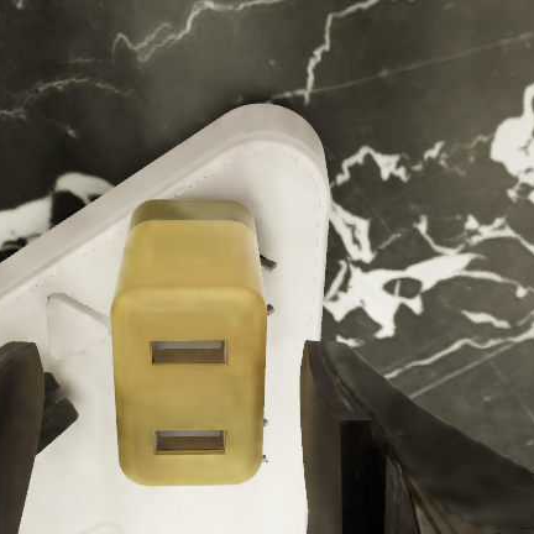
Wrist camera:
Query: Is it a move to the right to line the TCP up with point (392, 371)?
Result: Yes.
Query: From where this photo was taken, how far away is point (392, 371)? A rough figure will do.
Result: Around 0.22 m.
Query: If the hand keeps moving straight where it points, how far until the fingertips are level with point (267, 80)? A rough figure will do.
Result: Around 0.08 m.
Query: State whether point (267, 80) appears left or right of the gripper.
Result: Right.
